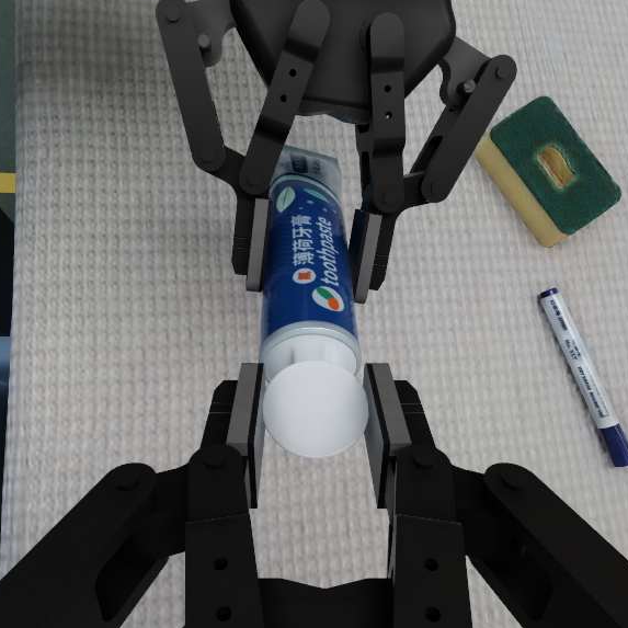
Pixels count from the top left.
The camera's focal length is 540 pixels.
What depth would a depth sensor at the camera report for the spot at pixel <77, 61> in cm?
40.0 centimeters.

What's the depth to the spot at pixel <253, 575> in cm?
9.1 centimeters.

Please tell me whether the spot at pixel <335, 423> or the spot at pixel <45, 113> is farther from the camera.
The spot at pixel <45, 113>.

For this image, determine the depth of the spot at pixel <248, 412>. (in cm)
13.8 centimeters.

